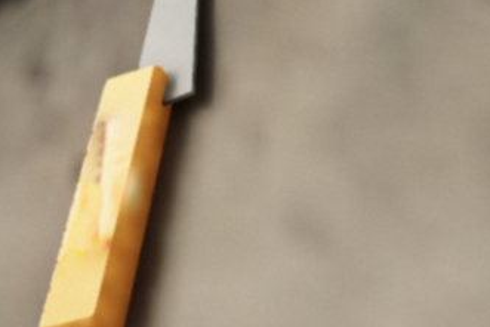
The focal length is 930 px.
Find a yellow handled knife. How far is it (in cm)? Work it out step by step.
Location: (132, 148)
Endpoints: (96, 119), (164, 140)
Size in the image = sqrt((164 - 96)^2 + (140 - 119)^2) = 71 px
True size: about 2.4 cm
Depth = focal length * true size / size in the image = 930 * 2.4 / 71 = 31.4 cm
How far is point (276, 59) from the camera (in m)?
0.299
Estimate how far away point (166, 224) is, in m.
0.276
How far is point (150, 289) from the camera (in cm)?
26.3
